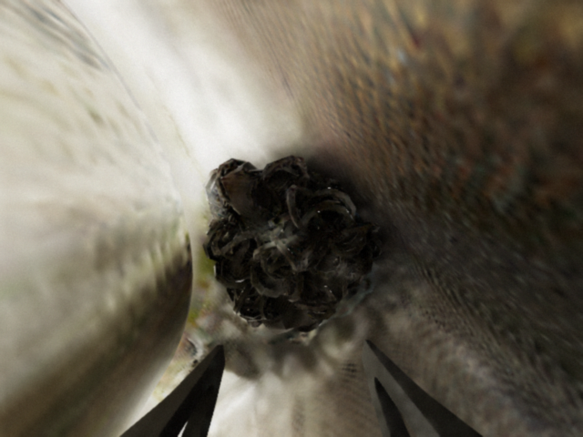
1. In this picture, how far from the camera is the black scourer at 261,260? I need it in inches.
From the lens, the black scourer at 261,260 is about 4.2 inches away.
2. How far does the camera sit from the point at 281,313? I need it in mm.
The distance from the camera to the point at 281,313 is 125 millimetres.
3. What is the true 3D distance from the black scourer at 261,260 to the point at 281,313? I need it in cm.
The Euclidean distance from the black scourer at 261,260 to the point at 281,313 measures 4.5 centimetres.
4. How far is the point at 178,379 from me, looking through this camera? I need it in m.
Relative to the camera, the point at 178,379 sits at a depth of 0.172 metres.
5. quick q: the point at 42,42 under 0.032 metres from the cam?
no
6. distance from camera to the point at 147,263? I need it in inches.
The distance between the lens and the point at 147,263 is 2.9 inches.
